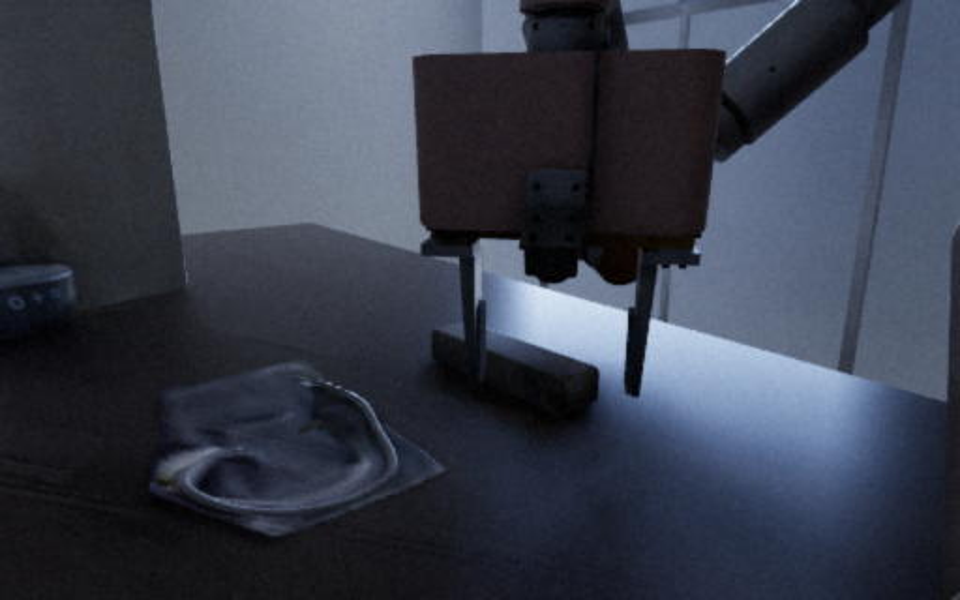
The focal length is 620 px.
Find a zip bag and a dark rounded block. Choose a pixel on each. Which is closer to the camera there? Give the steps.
Zip bag: at (308, 477), depth ≈ 32.1 cm
Dark rounded block: at (544, 375), depth ≈ 39.4 cm
Compare the depths: 32.1 < 39.4
Answer: zip bag
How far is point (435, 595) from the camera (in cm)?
24.3
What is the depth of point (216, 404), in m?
0.410
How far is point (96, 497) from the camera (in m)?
0.309
